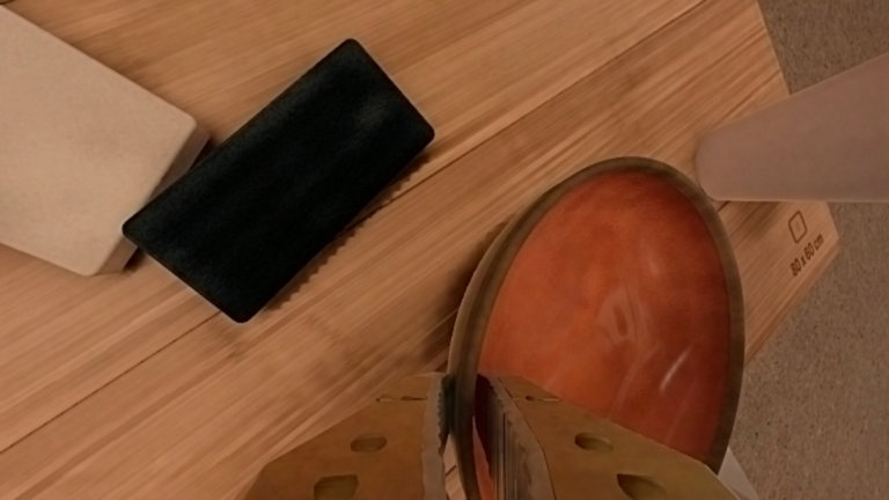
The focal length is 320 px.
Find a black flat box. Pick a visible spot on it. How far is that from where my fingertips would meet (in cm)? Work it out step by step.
Where the fingertips would meet: at (461, 392), depth ≈ 13.3 cm
Black flat box: at (271, 182), depth ≈ 14.2 cm
Ahead = object depth − fingertip depth = 14.2 − 13.3 = 0.9 cm
Right of the fingertips ≈ -8.3 cm
Down from the fingertips ≈ -8.8 cm
Distance = √(ahead² + right² + down²) = √(0.9² + (-8.3)² + (-8.8)²) = 12.1 cm
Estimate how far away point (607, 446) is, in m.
0.060
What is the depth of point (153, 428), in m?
0.151
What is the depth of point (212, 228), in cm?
13.5
